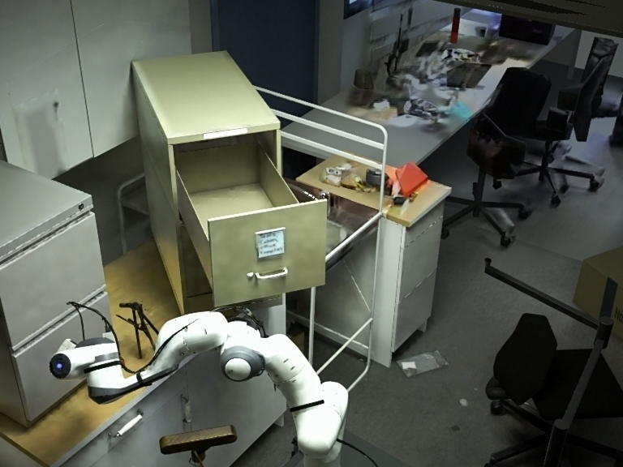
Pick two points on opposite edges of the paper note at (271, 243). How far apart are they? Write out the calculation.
Actual span ≈ 7.5 cm
Opposite edges: (258, 246), (283, 242)
Apparent span = sqrt((283 - 258)^2 + (246 - 242)^2) = 25 px
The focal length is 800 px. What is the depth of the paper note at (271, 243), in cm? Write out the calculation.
Distance from the camera = focal length * actual span / apparent span = 800 * 7.5 / 25 = 240.0 cm
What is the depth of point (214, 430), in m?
1.829
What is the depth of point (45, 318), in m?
2.429
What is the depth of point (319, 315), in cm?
428.2
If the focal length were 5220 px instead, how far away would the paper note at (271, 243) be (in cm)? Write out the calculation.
Distance from the camera = focal length * actual span / apparent span = 5220 * 7.5 / 25 = 1566.0 cm
